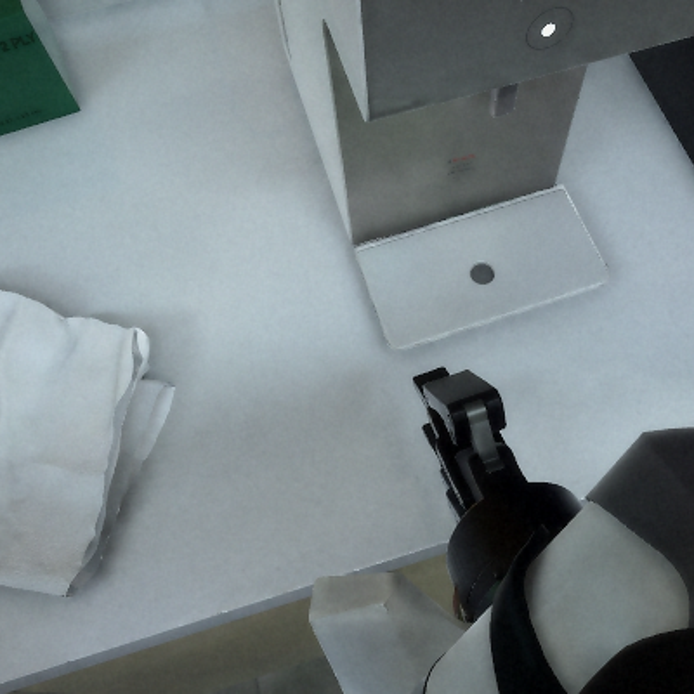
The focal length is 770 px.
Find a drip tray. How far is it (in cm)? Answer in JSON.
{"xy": [450, 274], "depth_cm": 60.1}
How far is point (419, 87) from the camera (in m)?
0.357
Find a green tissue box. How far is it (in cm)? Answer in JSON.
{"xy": [2, 89], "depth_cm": 67.0}
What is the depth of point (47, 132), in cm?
71.1
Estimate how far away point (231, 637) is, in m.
0.723
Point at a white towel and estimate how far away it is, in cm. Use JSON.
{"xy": [51, 422], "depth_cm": 57.5}
